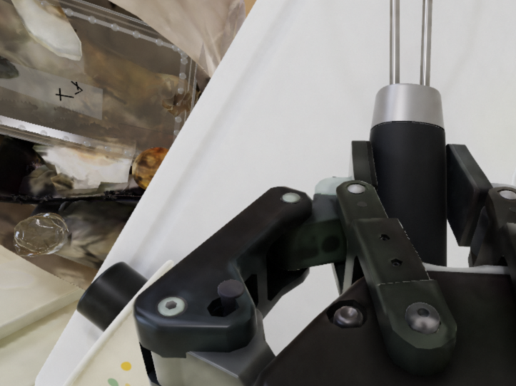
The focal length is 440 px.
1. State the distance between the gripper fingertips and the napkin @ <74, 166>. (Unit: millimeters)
425
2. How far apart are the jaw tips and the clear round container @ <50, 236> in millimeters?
380
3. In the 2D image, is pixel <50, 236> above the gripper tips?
no
